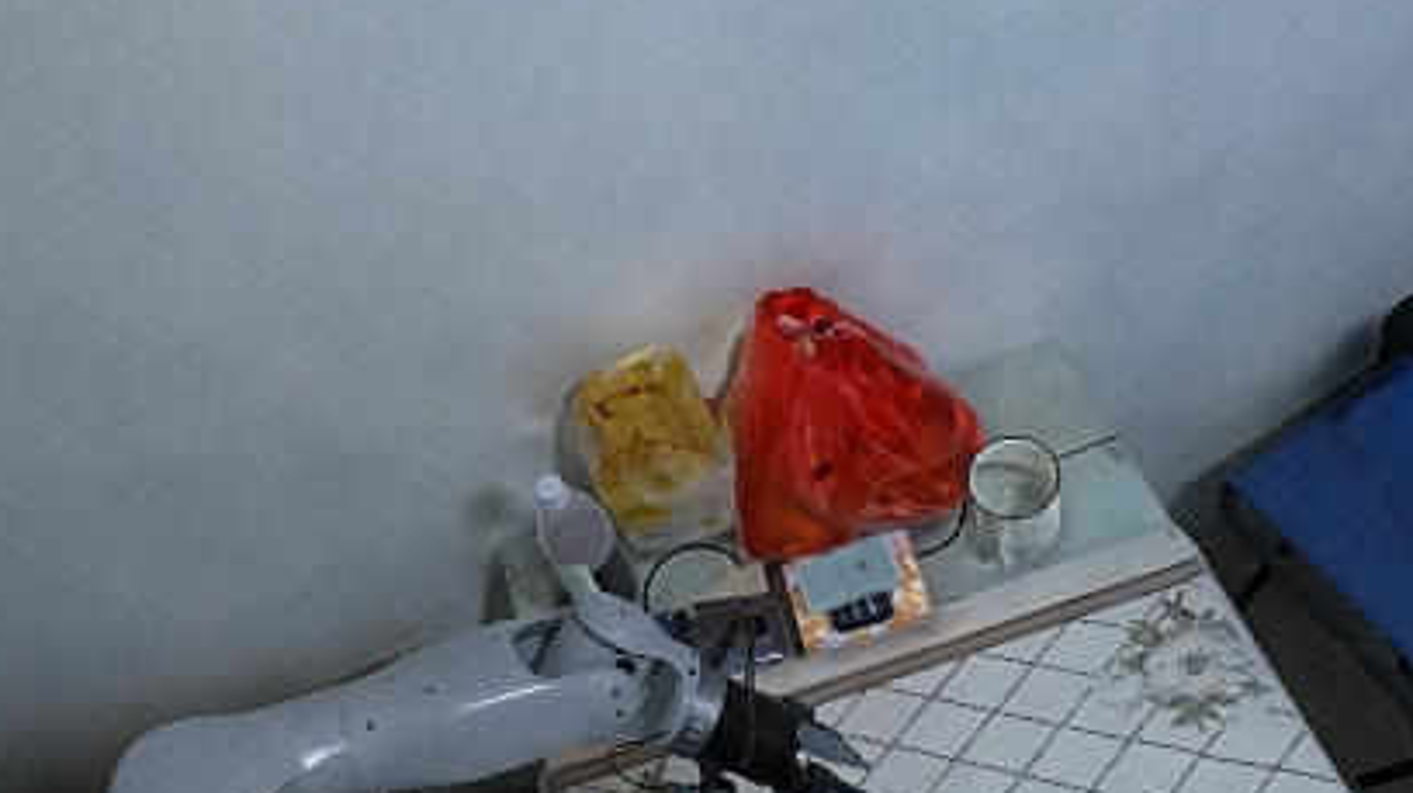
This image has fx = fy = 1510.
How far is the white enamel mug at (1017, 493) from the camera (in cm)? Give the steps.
True size ≈ 12.4 cm
Edge pixels: (1000, 437), (1035, 553)
Size in pixels = √((1035 − 1000)² + (553 − 437)²) = 121 px
Distance from the camera = focal length × true size / size in pixels = 1510 × 12.4 / 121 = 154.7 cm
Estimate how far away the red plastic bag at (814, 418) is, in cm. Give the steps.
True size ≈ 24.5 cm
Edge pixels: (724, 438), (952, 389)
Size in pixels = √((952 − 724)² + (438 − 389)²) = 233 px
Distance from the camera = focal length × true size / size in pixels = 1510 × 24.5 / 233 = 158.8 cm
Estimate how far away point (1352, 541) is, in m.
1.776
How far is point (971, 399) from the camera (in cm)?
171.4
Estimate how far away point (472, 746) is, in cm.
109.0
